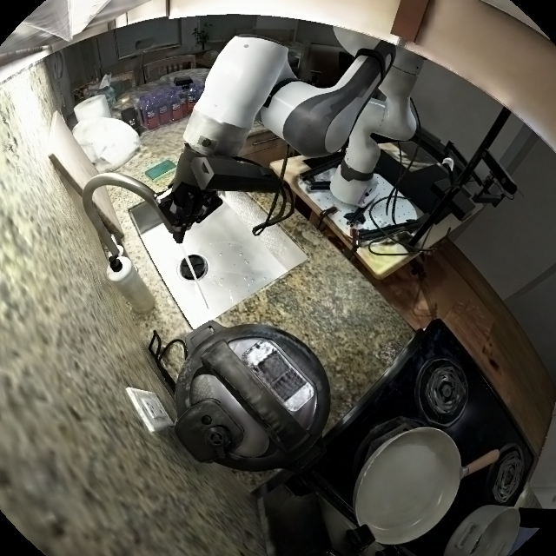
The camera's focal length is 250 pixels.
| the pale pan near (393, 490) depth from viewpoint (metres) | 0.365 |
| real distance pixel (131, 212) to the light cutting board near (67, 158) (metres) | 0.349 |
| camera depth of pixel (269, 434) (metres) | 0.281 |
| the light cutting board near (67, 158) camera range (metres) | 0.421 |
| camera range to pixel (292, 148) (metres) | 1.391 |
| pixel (273, 460) distance to camera (metres) | 0.269 |
| pixel (292, 148) ↔ the pale pan near (393, 490) distance (metres) | 1.632 |
